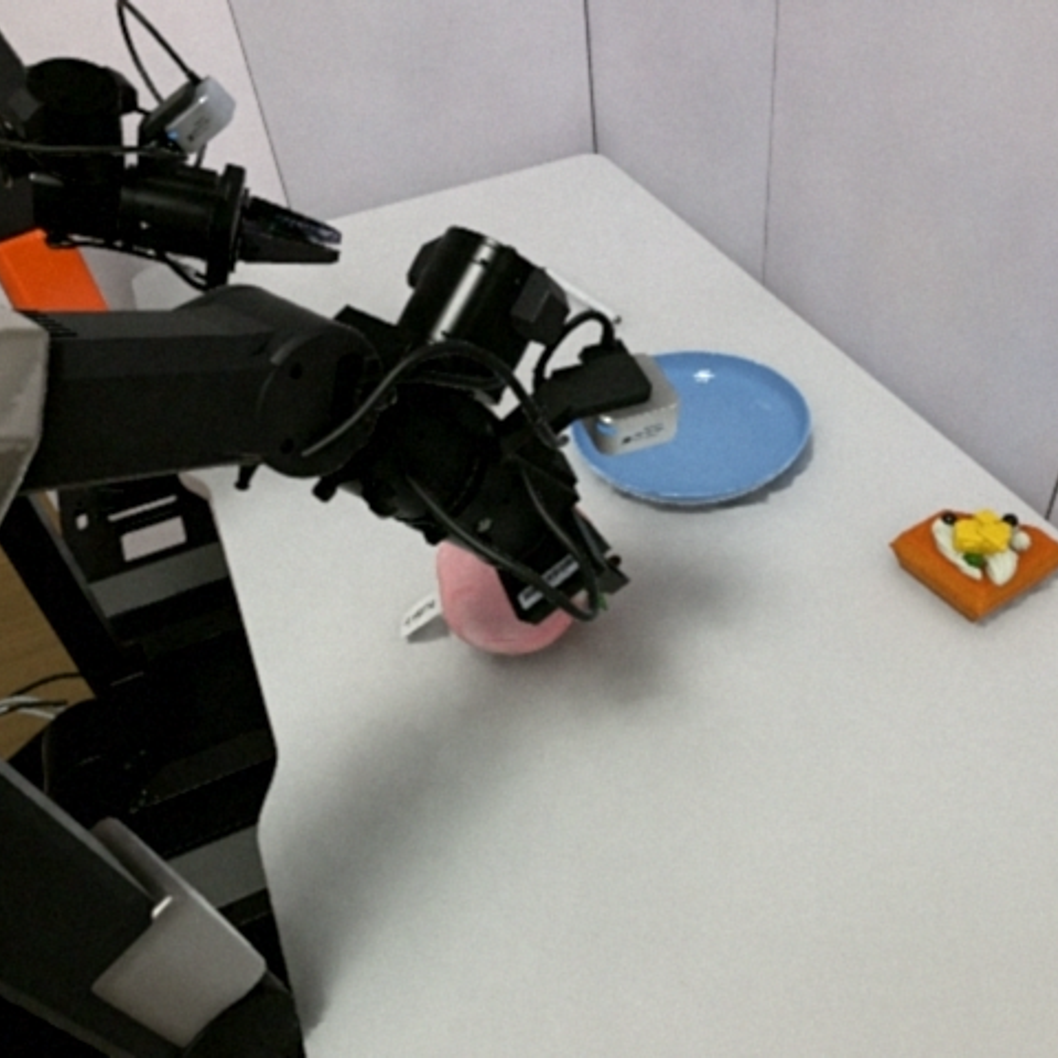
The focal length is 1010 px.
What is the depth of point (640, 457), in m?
0.851
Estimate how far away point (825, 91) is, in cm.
84.3
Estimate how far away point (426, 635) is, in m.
0.728
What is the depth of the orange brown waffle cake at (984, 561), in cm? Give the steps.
Physical span ≈ 7.2 cm
Endpoints: (954, 511), (1009, 601)
Span in the image = √((1009 − 954)² + (601 − 511)²) = 105 px
Distance = focal length × physical span ÷ span in the image = 1010 × 7.2 ÷ 105 = 69.3 cm
